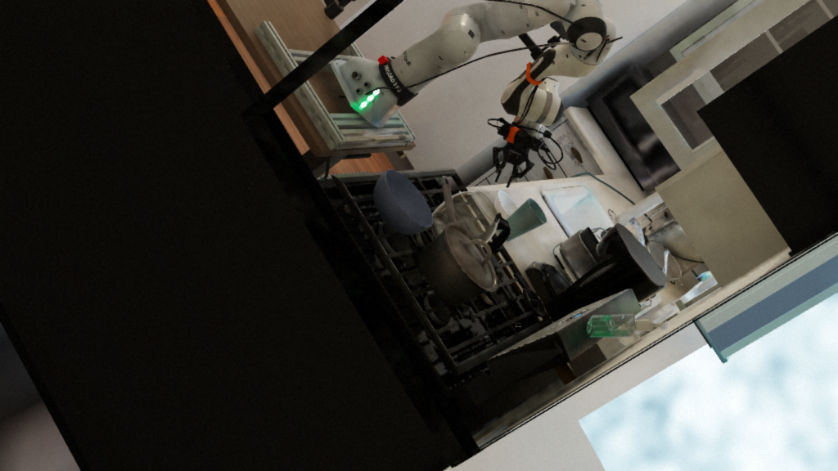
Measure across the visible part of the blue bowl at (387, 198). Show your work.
True size ≈ 16.0 cm
Edge pixels: (377, 181), (425, 229)
Size in pixels = √((425 − 377)² + (229 − 181)²) = 68 px
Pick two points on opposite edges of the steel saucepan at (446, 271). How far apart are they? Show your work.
True size ≈ 16.3 cm
Edge pixels: (428, 244), (466, 301)
Size in pixels = √((466 − 428)² + (301 − 244)²) = 69 px
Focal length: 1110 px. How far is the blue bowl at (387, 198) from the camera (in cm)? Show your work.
Distance = focal length × true size / size in pixels = 1110 × 16.0 / 68 = 261.2 cm
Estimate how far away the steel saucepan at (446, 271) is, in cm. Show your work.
Distance = focal length × true size / size in pixels = 1110 × 16.3 / 69 = 262.2 cm
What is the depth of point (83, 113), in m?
2.686
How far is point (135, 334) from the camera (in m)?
2.671
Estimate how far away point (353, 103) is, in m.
2.976
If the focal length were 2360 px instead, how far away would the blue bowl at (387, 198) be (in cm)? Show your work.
Distance = focal length × true size / size in pixels = 2360 × 16.0 / 68 = 555.3 cm
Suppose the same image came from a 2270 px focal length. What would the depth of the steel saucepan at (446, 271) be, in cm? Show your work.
Distance = focal length × true size / size in pixels = 2270 × 16.3 / 69 = 536.2 cm
